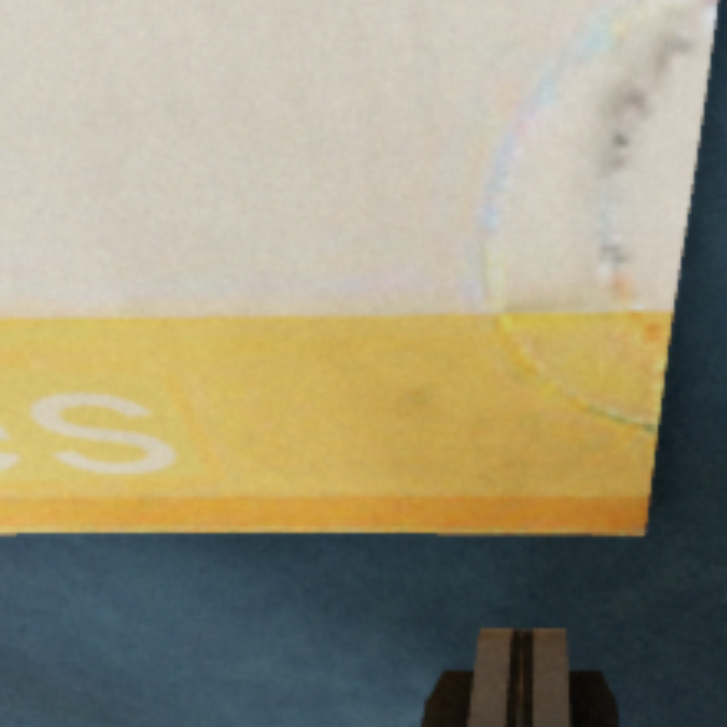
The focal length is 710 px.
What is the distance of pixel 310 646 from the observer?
174mm

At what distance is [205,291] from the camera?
100 mm

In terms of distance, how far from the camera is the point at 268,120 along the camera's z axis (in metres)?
0.08

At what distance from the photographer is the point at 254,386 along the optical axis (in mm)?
111

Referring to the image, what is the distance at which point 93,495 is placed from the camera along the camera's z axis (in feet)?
0.45

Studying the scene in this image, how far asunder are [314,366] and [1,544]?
9.0cm

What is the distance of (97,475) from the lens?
132mm

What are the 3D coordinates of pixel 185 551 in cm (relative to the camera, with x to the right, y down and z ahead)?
(-3.1, 3.5, 15.7)

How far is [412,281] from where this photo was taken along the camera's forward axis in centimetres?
9.2

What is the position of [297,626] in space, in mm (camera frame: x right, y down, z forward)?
(-11, 56, 169)

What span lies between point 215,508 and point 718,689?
124 millimetres

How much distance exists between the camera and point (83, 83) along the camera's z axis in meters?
0.09

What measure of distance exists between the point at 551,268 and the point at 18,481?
0.317 feet

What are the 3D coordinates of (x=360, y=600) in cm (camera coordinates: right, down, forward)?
(0.2, 4.8, 15.9)

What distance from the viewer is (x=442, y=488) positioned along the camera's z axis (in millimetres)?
120
